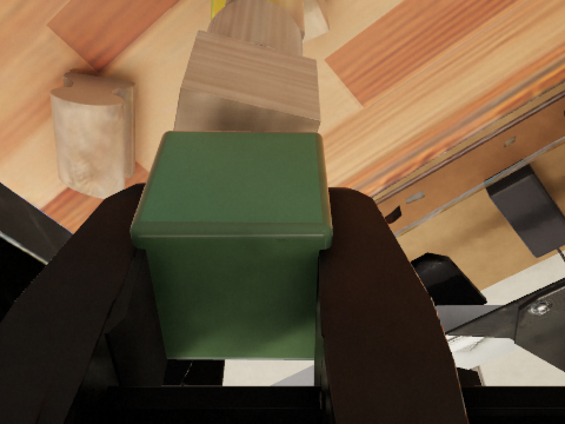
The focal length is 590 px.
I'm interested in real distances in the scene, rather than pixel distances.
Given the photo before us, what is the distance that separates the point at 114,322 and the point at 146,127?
0.228 metres

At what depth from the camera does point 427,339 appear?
69 mm

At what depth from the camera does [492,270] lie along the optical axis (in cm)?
86.2

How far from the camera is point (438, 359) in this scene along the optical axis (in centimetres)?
6.7

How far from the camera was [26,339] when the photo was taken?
71mm

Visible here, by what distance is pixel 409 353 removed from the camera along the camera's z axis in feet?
0.221

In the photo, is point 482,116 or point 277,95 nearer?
point 277,95

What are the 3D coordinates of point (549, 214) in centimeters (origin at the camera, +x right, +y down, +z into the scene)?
(34.0, 0.4, 74.7)

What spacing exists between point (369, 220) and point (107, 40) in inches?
8.19

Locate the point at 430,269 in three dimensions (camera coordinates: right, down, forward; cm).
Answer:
(9.0, 3.5, 35.9)

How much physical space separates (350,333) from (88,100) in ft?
0.693

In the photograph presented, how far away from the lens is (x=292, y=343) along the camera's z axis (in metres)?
0.097

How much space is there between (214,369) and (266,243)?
486mm

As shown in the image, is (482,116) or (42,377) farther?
(482,116)

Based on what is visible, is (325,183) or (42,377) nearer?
(42,377)

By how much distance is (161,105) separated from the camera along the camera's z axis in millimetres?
282

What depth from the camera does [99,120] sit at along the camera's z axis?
253 mm
